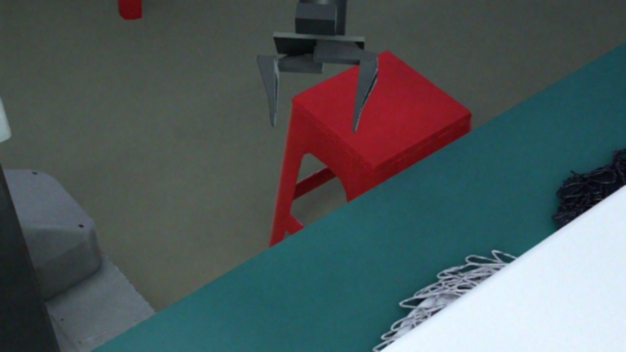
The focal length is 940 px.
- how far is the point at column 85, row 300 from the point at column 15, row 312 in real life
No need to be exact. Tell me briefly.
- 0.3 m
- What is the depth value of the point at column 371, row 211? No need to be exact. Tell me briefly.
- 1.3 m from the camera.
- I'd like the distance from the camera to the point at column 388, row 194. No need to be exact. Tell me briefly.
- Around 1.3 m.
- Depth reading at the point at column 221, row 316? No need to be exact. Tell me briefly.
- About 1.1 m from the camera.
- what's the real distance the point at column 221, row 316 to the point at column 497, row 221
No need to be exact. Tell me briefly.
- The distance is about 0.4 m.
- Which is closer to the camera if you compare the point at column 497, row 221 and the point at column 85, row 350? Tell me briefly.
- The point at column 497, row 221 is in front.
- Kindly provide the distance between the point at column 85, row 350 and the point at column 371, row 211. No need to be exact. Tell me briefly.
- Around 0.7 m, point to point.
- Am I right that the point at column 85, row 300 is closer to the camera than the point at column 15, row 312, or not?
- No
